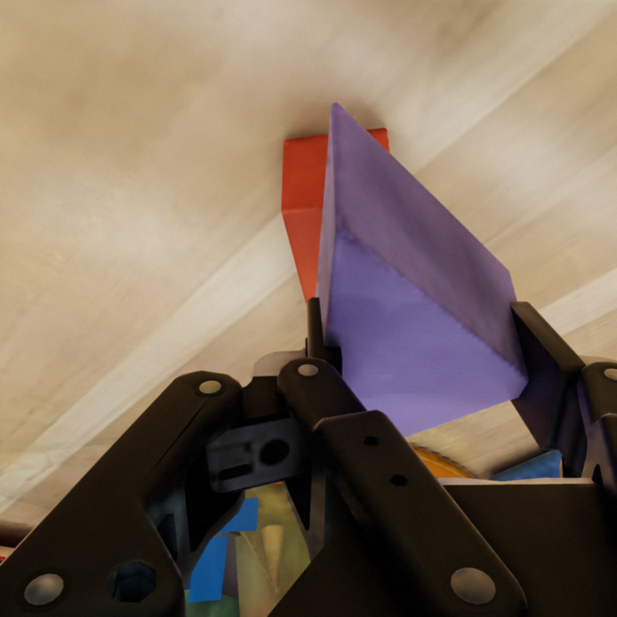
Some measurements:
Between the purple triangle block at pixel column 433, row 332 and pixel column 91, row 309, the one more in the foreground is the purple triangle block at pixel column 433, row 332.
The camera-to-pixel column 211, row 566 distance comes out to 13.5 in.
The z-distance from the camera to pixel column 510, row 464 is 16.6 in.
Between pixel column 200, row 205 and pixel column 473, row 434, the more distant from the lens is pixel column 473, row 434.
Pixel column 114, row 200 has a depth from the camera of 9.4 in.
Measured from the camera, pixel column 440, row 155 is 8.7 in away.
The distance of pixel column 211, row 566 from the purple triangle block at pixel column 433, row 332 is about 10.7 in.
